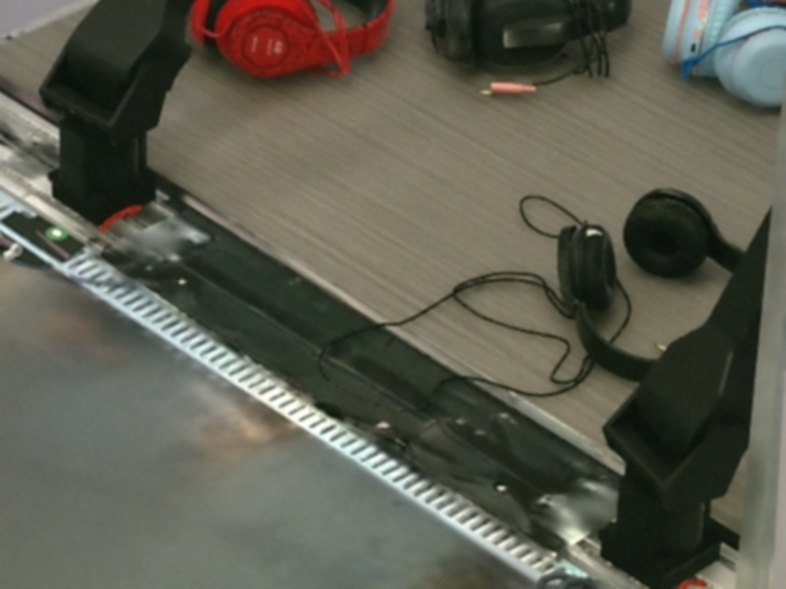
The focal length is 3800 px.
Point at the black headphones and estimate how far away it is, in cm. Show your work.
Location: (659, 238)
Edge pixels: (648, 274), (709, 213)
Size in the image = sqrt((709 - 648)**2 + (274 - 213)**2) = 86 px
Real size ~ 6.9 cm
Distance = focal length * real size / size in the image = 3800 * 6.9 / 86 = 304.9 cm
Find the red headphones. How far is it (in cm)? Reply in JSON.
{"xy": [262, 43], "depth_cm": 318.3}
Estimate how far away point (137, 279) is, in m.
2.967
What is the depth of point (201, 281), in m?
2.966
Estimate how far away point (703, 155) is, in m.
3.137
